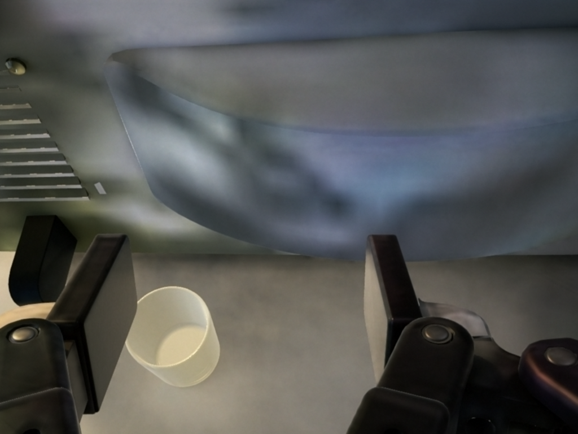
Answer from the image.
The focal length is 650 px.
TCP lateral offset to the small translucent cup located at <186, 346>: Left: 41 mm
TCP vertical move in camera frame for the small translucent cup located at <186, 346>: Down
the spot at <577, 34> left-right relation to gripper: Right
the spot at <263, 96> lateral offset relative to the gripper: Right: 2 mm
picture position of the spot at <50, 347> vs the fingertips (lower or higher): Lower
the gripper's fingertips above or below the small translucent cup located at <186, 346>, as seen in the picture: Above
